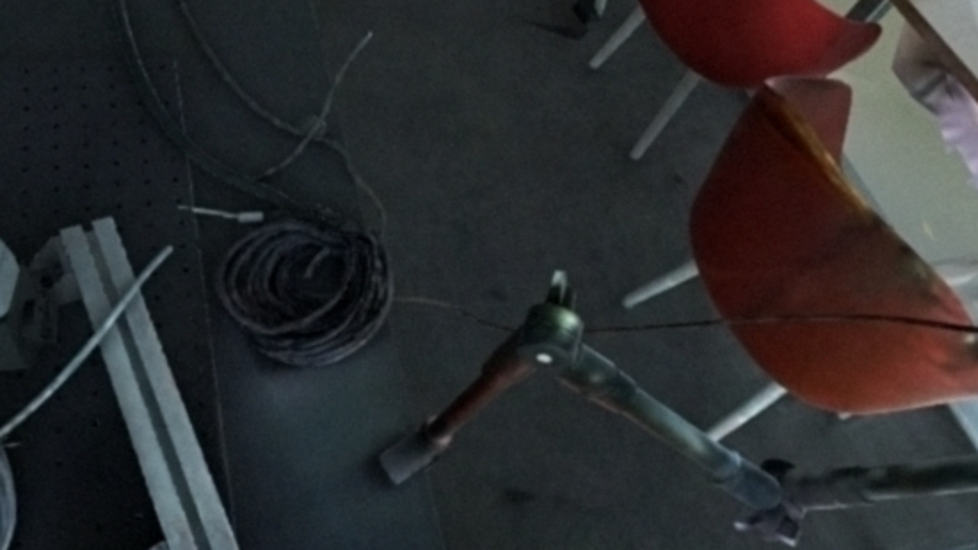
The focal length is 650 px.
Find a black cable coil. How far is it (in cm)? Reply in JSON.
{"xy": [331, 331], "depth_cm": 55.5}
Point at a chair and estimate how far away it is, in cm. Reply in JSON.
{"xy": [790, 180], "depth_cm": 96.8}
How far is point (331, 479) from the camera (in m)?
0.526
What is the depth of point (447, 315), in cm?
154.9
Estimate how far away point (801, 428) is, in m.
1.607
